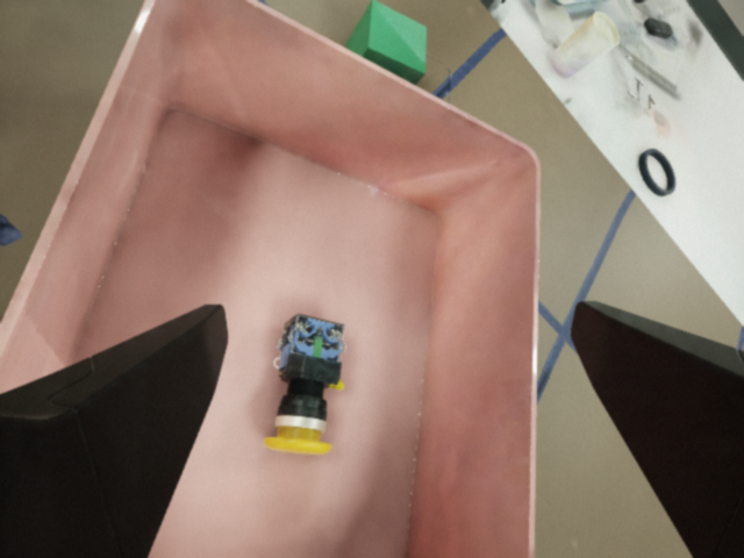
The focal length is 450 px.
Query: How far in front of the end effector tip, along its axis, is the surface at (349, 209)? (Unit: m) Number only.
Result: 0.234
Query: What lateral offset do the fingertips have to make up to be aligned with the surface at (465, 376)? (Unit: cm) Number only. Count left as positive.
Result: -5.8
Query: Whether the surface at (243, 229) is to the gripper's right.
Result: No.
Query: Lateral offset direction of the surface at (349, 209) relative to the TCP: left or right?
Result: left
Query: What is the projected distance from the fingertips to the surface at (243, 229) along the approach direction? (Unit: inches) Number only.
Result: 7.4
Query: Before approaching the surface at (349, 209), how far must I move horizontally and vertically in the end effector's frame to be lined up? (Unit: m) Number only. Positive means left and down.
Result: (0.018, 0.033)
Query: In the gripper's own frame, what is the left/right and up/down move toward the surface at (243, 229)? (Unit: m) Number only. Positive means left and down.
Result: (0.086, 0.033)
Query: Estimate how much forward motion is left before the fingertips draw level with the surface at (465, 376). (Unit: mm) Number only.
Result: 146
